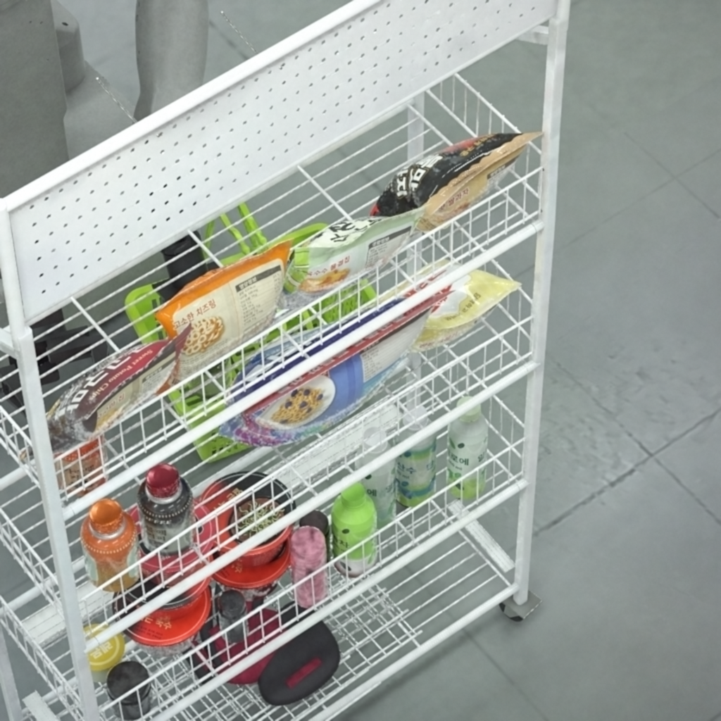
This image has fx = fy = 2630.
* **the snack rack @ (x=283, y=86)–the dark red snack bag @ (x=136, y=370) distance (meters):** 0.35
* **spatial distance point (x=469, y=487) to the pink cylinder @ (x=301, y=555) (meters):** 0.29
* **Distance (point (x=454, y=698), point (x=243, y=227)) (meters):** 0.93
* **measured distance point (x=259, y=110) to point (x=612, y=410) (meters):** 1.57
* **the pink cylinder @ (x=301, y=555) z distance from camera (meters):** 3.29
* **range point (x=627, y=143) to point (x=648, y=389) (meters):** 0.50
